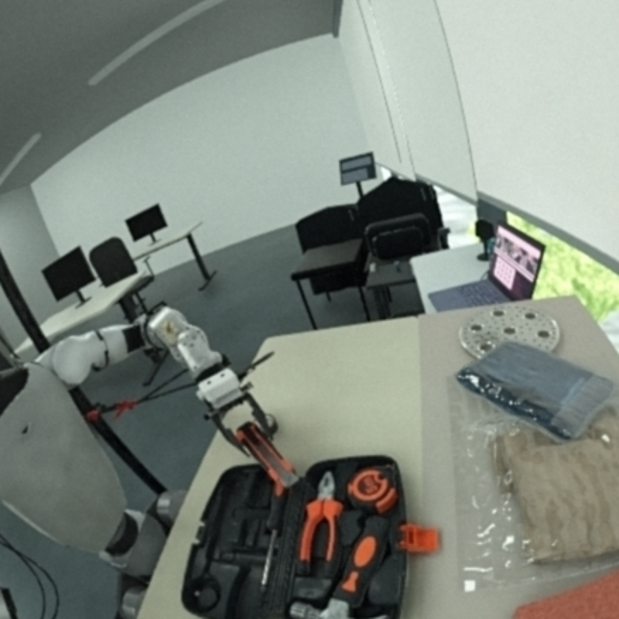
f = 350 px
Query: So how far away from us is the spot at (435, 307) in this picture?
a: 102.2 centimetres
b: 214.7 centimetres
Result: a
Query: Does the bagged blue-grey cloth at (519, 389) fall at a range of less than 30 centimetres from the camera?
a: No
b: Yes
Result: a
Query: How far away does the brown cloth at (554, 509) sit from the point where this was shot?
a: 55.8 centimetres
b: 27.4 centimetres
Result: b
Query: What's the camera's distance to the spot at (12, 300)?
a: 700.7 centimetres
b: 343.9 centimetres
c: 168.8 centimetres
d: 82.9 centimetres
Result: d
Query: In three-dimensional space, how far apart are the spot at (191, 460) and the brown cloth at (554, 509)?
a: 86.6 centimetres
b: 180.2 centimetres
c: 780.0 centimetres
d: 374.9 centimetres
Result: b
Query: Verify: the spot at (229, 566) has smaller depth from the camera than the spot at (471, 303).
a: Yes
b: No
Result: a
